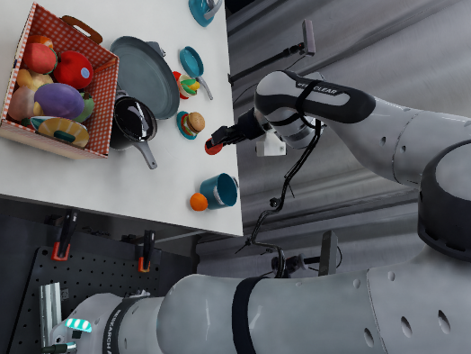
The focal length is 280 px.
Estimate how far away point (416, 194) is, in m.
1.254
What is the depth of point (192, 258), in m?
1.920
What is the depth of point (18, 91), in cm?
51.6
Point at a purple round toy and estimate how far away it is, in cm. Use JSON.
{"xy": [52, 96], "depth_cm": 50.1}
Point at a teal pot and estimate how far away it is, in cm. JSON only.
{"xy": [224, 188], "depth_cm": 100.6}
